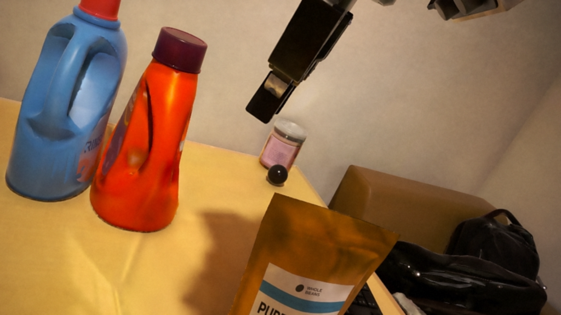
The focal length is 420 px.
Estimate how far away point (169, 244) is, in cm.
64.1
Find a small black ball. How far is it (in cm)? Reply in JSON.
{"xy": [279, 172], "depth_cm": 95.5}
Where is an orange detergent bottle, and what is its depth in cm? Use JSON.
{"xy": [137, 169], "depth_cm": 60.9}
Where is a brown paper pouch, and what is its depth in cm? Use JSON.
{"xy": [337, 249], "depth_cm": 46.9}
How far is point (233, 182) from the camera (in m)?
0.904
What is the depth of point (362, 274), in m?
0.484
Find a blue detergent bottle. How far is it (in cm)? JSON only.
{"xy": [75, 139], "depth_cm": 58.4}
